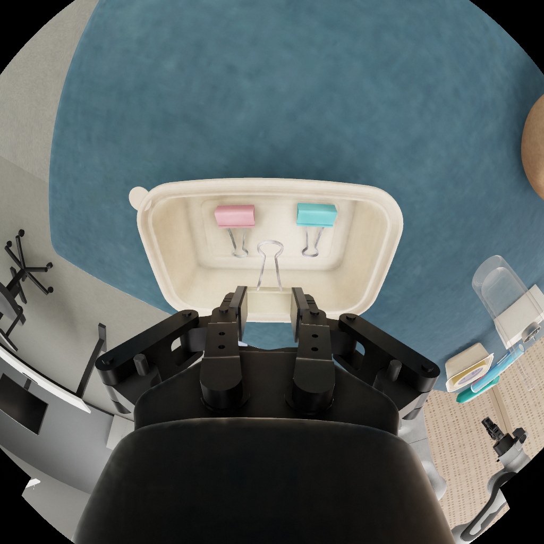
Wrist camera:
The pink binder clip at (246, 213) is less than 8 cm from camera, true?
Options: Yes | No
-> No
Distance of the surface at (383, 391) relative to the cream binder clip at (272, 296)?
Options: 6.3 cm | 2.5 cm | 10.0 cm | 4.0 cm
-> 10.0 cm
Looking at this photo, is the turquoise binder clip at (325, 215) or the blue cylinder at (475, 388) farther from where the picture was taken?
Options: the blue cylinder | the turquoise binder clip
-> the blue cylinder
